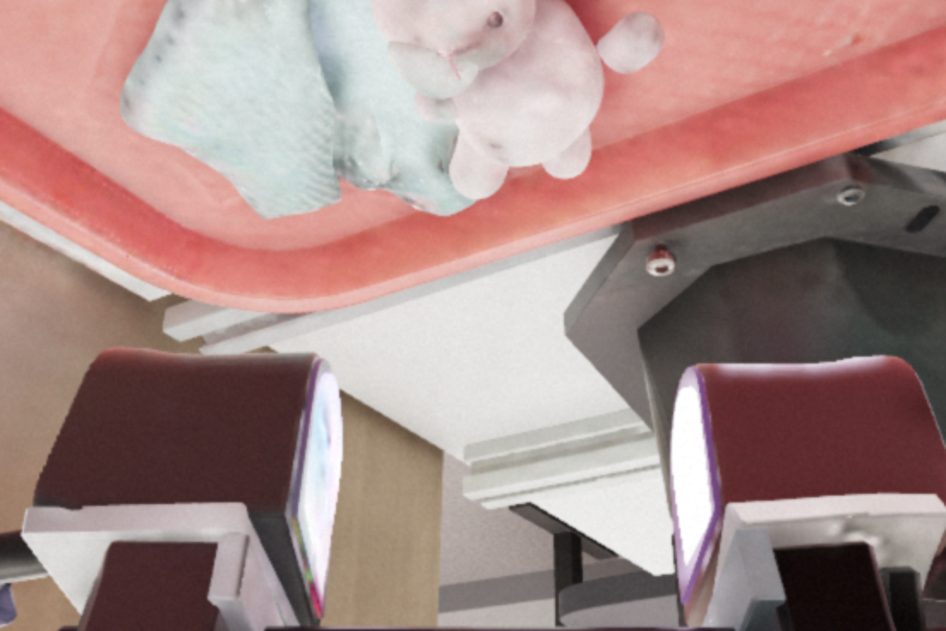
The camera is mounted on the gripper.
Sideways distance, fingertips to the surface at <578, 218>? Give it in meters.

0.021 right

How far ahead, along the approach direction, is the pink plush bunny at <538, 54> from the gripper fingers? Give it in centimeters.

10.9

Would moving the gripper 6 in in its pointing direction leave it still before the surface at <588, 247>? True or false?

True

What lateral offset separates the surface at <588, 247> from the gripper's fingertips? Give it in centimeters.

3.1 right

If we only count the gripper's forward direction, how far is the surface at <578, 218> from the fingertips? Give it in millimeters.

140

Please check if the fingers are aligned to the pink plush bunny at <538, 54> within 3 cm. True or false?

True

